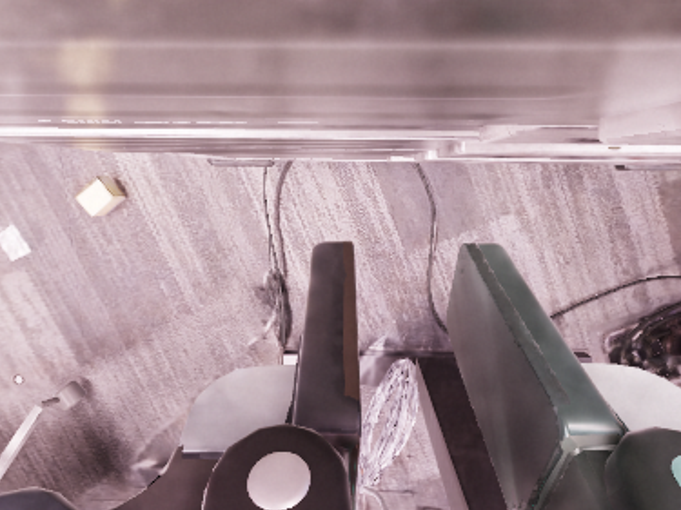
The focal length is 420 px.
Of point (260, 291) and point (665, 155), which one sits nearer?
point (665, 155)

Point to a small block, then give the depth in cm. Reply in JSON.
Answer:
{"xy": [102, 189], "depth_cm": 79.9}

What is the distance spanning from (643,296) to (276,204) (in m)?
0.773

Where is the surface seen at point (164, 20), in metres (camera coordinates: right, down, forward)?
(-0.012, -0.015, 0.027)

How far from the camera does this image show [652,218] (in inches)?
32.56

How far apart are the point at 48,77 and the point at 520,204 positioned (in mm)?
876

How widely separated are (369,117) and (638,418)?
0.058 meters

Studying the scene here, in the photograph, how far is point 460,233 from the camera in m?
0.842

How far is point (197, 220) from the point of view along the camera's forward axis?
84.9 cm

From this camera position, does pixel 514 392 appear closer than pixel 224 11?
No

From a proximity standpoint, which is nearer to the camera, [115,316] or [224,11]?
[224,11]

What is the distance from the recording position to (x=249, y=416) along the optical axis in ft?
0.152

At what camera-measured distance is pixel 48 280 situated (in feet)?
2.891

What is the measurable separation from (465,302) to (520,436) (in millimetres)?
24

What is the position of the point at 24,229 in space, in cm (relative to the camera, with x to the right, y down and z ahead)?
(-64.9, -5.2, 86.1)

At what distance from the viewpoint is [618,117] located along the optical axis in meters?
0.071

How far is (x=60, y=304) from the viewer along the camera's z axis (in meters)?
0.891

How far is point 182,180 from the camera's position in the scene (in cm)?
83.4
